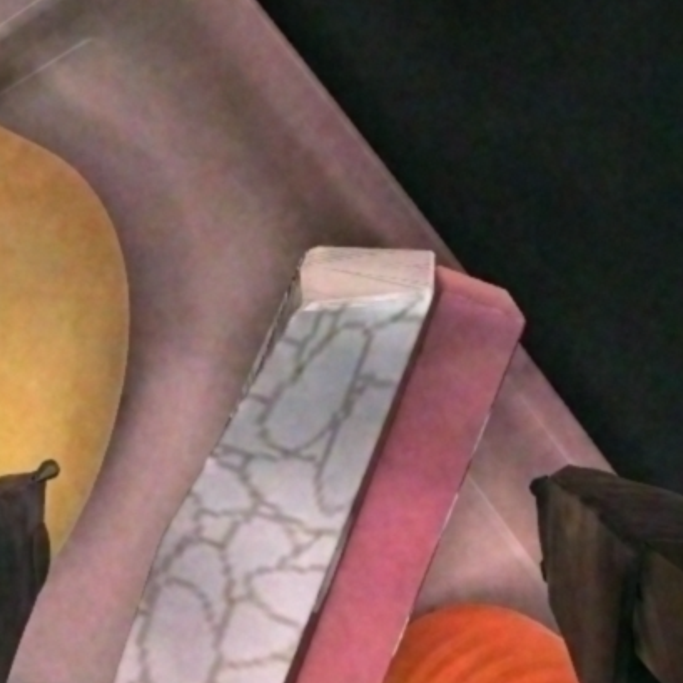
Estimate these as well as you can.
what move, relative to the hand itself, reaches the surface at (137, 92)
Options: right: 2 centimeters; up: 2 centimeters; forward: 7 centimeters | left: 2 centimeters; down: 2 centimeters; forward: 7 centimeters | right: 2 centimeters; down: 2 centimeters; forward: 7 centimeters | left: 2 centimeters; up: 2 centimeters; forward: 7 centimeters
left: 2 centimeters; up: 2 centimeters; forward: 7 centimeters
How far away from the fingertips is the surface at (308, 416)? Measure in centimetres. A rough figure will do.
2 centimeters
sideways move needed to align with the surface at (50, 418)?
Options: left: 3 centimeters | right: 3 centimeters
left: 3 centimeters
Advance the TCP 1.9 centimeters along its approach direction: would it remain short of the surface at (50, 418)?
Options: Yes | No
Yes
